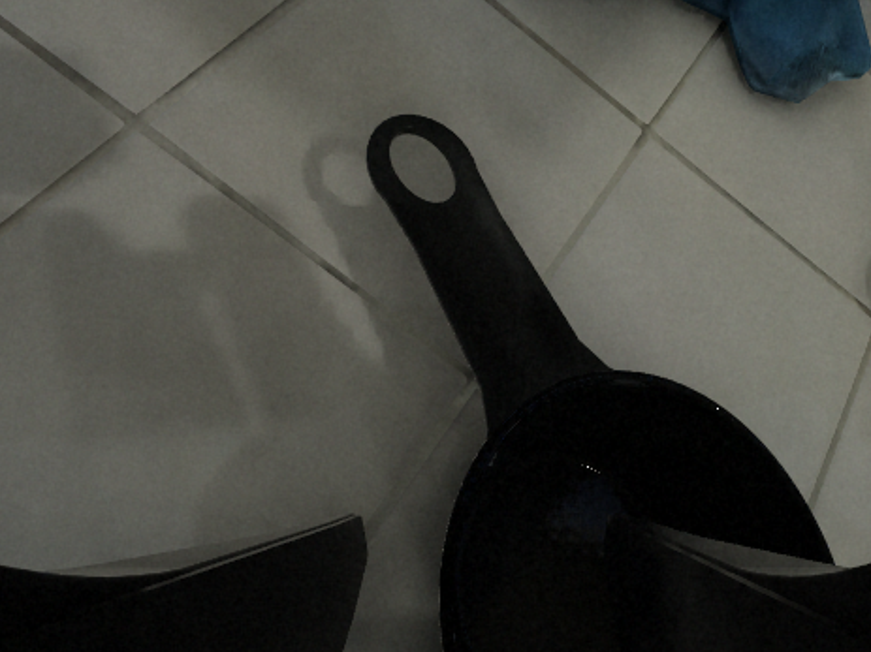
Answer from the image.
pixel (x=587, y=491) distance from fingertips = 0.06 metres
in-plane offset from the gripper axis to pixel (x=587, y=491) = right 0.03 metres and down 0.03 metres
